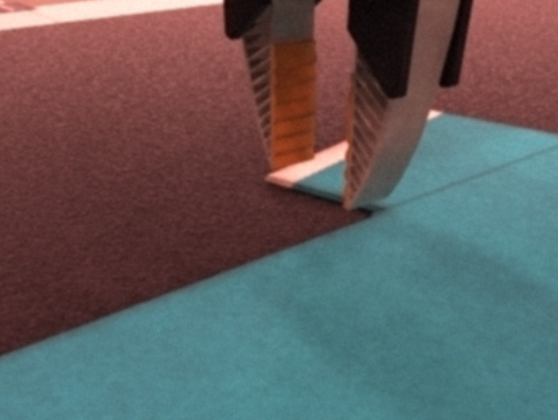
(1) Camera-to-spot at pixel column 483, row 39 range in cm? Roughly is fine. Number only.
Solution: 51
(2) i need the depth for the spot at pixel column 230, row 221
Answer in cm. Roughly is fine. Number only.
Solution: 25
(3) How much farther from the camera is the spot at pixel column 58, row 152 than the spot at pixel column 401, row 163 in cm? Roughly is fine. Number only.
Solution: 12
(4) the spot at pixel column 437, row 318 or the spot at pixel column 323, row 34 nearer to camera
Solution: spot at pixel column 437, row 318
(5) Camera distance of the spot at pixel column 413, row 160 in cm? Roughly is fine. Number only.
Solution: 29
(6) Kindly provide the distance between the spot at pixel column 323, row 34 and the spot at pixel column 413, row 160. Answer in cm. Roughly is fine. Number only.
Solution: 25
